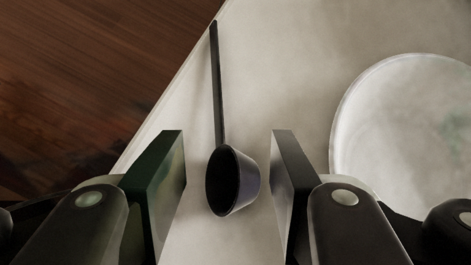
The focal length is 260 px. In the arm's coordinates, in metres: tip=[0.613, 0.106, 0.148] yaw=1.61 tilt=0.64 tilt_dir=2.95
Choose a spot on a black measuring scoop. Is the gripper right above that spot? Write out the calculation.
Black measuring scoop: at (227, 189)
Spot straight below the gripper: (212, 172)
Error right in the picture ≈ 0.009 m
Error up in the picture ≈ -0.009 m
Picture right, in the arm's axes = (cos(yaw), sin(yaw)) = (cos(1.61), sin(1.61)) = (-0.039, 0.999)
Picture up, in the arm's axes = (-sin(yaw), cos(yaw)) = (-0.999, -0.039)
Move = error right × picture right + error up × picture up = 0.009 × (-0.039, 0.999) + (-0.009) × (-0.999, -0.039) = (0.009, 0.009) m
Target = tip + move = (0.613, 0.106) + (0.009, 0.009) = (0.622, 0.115) m
Length of the move = √(0.009² + 0.009²) = 0.013 m
Lined up (within 0.02 m)? 0.013 < 0.02, so yes
